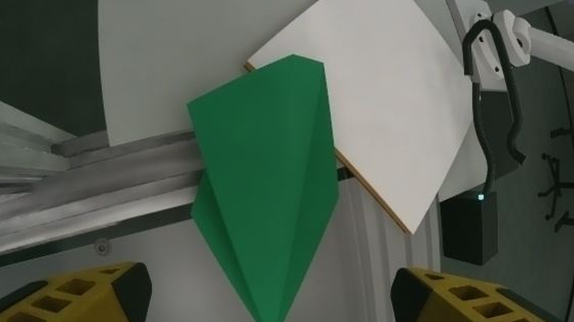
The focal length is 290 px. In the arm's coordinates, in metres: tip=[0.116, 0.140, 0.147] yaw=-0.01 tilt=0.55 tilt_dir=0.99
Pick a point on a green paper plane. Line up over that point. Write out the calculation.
Green paper plane: pixel (255, 168)
Going straight down, the gripper lands at: (231, 239)
Error right in the picture ≈ 0.010 m
Error up in the picture ≈ 0.042 m
Picture right, in the arm's axes = (cos(yaw), sin(yaw)) = (cos(-0.01), sin(-0.01)) = (1.000, -0.010)
Picture up, in the arm's axes = (-sin(yaw), cos(yaw)) = (0.010, 1.000)
Move = error right × picture right + error up × picture up = 0.010 × (1.000, -0.010) + 0.042 × (0.010, 1.000) = (0.010, 0.042) m
Goal = tip + move = (0.116, 0.140) + (0.010, 0.042) = (0.126, 0.182) m
Distance to move = √(0.010² + 0.042²) = 0.043 m
Lined up before the move (within 0.02 m)? 0.043 ≥ 0.02, so no
